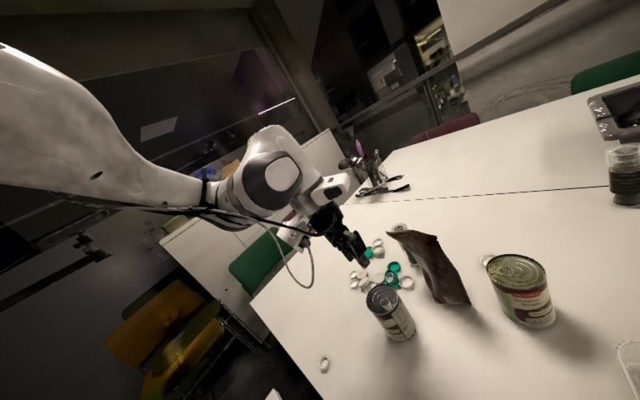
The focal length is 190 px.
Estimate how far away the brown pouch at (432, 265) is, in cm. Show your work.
Physical span ≈ 19.9 cm
Edge pixels: (407, 230), (460, 303)
Span in pixels = √((460 - 407)² + (303 - 230)²) = 90 px
Depth = focal length · physical span / span in pixels = 190 · 19.9 / 90 = 42.0 cm
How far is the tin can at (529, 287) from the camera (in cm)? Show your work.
Physical span ≈ 8.8 cm
Edge pixels: (498, 300), (547, 281)
Span in pixels = √((547 - 498)² + (300 - 281)²) = 53 px
Depth = focal length · physical span / span in pixels = 190 · 8.8 / 53 = 31.5 cm
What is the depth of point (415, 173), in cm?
107.6
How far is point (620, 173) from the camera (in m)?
0.395
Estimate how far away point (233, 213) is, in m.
0.297
